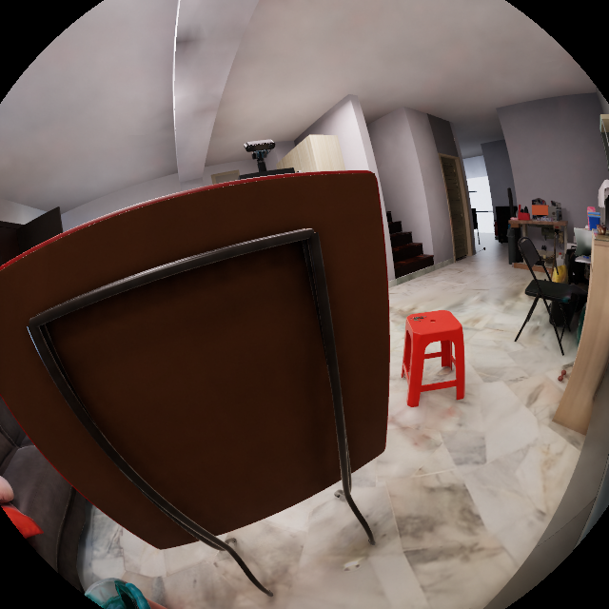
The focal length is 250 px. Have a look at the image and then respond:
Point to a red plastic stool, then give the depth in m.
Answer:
(414,347), 1.185 m

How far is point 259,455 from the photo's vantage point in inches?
20.10

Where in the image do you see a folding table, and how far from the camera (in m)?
(245, 307), 0.414 m

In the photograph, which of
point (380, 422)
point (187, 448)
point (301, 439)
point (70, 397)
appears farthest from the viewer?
point (380, 422)

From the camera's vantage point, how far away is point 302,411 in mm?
534

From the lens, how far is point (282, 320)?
0.45 meters

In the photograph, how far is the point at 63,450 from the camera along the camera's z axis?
0.921 feet

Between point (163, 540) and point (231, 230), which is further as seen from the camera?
point (163, 540)

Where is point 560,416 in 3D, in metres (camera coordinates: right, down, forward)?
(1.280, 0.558, 0.687)

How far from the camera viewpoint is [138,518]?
0.39 metres

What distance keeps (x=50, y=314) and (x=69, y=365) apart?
0.352 ft

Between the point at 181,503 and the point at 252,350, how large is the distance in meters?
0.48

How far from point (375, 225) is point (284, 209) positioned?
8.21 inches

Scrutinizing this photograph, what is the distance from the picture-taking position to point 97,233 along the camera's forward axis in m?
0.27

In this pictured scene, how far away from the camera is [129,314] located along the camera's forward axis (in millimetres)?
324

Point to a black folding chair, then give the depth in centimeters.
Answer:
(543, 285), 130.6 centimeters

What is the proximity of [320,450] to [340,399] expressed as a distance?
232mm

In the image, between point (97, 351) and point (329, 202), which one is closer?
point (97, 351)

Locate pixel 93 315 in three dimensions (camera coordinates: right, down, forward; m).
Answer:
(-0.327, 0.017, 0.293)

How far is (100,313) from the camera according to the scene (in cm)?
29.9
